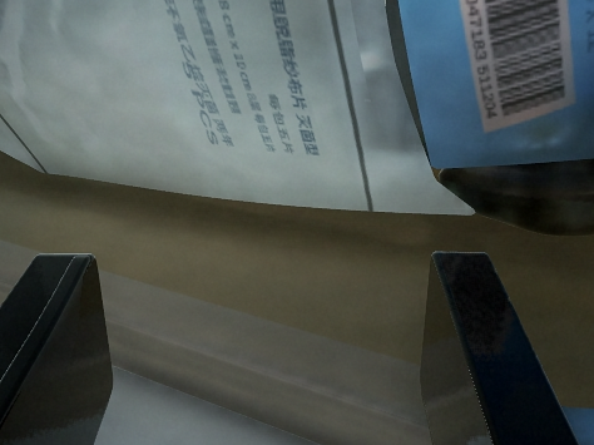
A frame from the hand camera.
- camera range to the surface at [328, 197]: 6.0 in
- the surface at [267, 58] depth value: 5.0 in
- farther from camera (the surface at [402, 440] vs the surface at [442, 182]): the surface at [442, 182]
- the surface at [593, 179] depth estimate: 5.1 in
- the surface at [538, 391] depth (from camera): 2.5 in
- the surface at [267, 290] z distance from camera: 5.9 in
